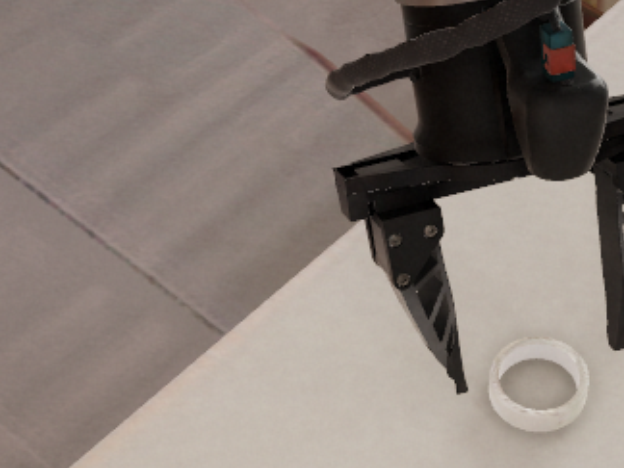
**width check, the clear tape roll vs 6.2 cm: is it wider
[A] Yes
[B] No**
[B]

**From this vantage point, how far off is the clear tape roll?
[A] 22 cm
[B] 68 cm
[C] 39 cm
[D] 13 cm**
[B]

